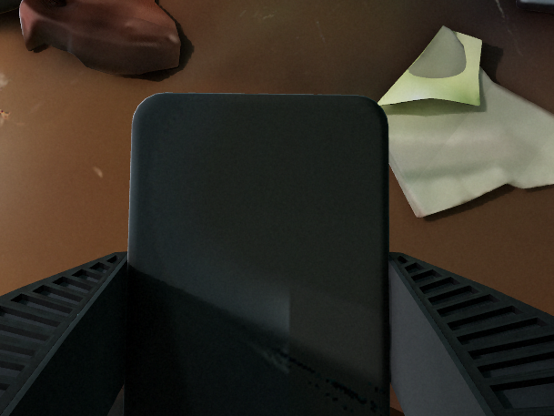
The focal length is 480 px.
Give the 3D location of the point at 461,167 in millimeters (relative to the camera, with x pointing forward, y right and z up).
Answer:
(266, 102, 22)

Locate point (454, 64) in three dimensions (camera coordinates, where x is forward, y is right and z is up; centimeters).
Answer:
(27.0, 9.9, 8.0)

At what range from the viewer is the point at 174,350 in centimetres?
10.7

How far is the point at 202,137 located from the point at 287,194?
0.02 meters

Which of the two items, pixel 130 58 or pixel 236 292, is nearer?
pixel 236 292

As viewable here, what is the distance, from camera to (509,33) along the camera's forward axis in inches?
10.91

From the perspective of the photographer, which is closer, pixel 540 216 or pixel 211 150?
pixel 211 150

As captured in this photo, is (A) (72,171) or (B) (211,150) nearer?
(B) (211,150)

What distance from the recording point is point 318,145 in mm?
112

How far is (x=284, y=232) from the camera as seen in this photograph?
0.360ft

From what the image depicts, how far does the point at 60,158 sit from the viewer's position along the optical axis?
28.3cm

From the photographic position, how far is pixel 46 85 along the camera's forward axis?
289mm

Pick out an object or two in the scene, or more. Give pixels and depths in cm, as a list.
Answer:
- reddish-brown cloth [65, 6]: 29.0 cm
- beige cloth [476, 153]: 26.6 cm
- dark grey rectangular block [292, 218]: 11.0 cm

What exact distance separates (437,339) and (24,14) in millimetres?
300

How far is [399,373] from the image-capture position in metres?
0.10

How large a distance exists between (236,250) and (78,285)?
34mm

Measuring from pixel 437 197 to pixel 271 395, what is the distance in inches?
7.35

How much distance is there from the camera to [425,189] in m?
0.27
